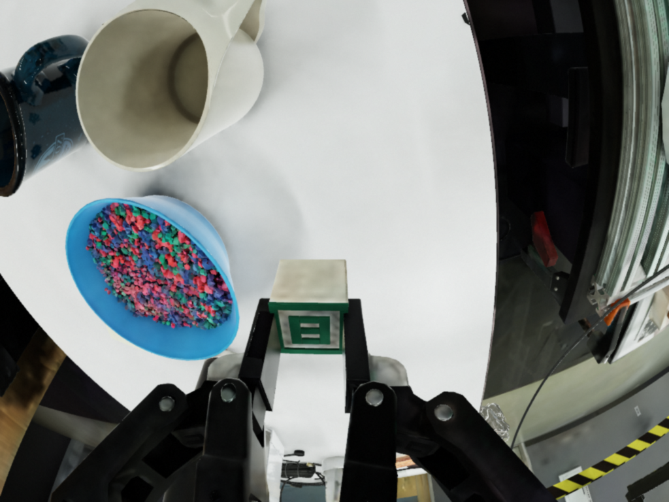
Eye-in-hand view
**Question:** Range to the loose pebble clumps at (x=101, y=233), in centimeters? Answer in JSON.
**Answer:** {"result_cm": 20.4}

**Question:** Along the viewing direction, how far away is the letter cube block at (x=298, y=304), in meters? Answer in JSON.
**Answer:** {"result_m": 0.102}

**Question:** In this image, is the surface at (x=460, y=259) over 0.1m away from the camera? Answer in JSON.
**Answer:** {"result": true}

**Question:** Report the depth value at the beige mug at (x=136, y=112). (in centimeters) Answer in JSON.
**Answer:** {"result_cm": 14.5}

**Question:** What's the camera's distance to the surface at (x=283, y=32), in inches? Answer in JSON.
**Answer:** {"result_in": 6.6}

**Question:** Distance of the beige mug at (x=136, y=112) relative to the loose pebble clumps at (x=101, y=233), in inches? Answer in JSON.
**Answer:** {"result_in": 4.7}

